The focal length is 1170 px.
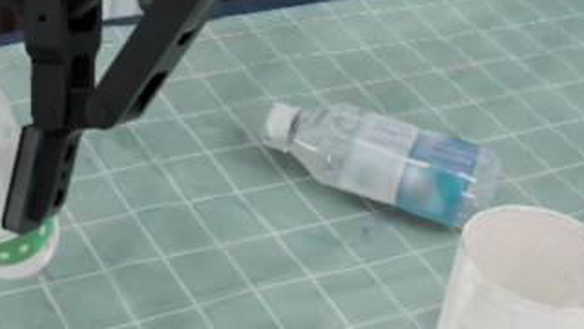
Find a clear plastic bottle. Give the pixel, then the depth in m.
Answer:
(387, 147), 0.765 m

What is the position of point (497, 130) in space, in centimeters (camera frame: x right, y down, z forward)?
(15.5, -2.5, 90.4)

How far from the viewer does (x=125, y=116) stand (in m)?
0.374

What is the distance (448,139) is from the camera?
77.1 cm

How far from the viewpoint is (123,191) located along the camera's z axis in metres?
0.763

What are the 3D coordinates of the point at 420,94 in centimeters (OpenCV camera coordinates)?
(10.1, -5.5, 93.3)

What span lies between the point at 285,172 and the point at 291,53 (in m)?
0.173

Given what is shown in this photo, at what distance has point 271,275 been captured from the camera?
2.346 feet

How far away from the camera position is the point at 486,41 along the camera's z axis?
3.374ft

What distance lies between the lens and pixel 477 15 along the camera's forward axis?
106.8cm

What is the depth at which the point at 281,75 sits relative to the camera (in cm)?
92.3

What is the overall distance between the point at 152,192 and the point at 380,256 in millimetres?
155

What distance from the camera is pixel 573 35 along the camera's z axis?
1064 millimetres
